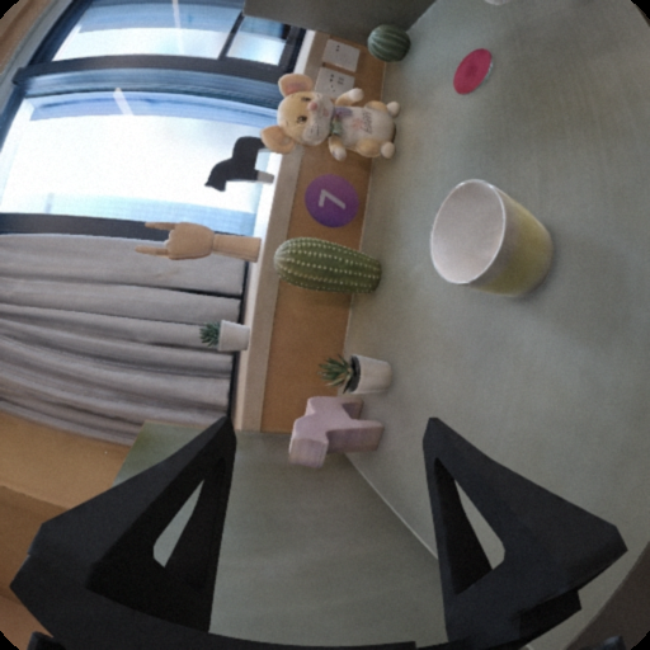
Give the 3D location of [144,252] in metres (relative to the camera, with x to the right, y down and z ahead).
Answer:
(-0.401, -0.162, 0.588)

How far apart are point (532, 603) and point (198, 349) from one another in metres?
0.862

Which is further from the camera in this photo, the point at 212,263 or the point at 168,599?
the point at 212,263

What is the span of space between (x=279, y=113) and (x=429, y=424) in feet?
1.983

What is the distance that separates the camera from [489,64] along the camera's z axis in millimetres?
273

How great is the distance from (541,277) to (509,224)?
7.3cm

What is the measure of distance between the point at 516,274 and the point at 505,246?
0.109ft

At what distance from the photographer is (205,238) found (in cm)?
62.0

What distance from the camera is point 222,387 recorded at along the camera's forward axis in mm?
786

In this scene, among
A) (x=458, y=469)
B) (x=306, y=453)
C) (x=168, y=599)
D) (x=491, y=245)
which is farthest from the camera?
(x=306, y=453)

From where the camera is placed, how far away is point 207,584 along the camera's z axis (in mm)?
67

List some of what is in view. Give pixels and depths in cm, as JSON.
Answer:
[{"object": "cream plush mouse toy", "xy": [319, 118], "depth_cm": 48.3}, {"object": "wooden hand model", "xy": [183, 236], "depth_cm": 60.9}, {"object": "small potted succulent", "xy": [231, 334], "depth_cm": 57.6}]

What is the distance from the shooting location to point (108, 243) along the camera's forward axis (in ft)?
2.446

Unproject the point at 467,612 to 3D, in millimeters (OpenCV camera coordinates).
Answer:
(39, 79, 51)

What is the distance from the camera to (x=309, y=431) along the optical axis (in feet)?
1.327

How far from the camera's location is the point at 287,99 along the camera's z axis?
1.577ft

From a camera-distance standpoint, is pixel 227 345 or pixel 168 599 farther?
pixel 227 345

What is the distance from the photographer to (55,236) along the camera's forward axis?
2.294ft
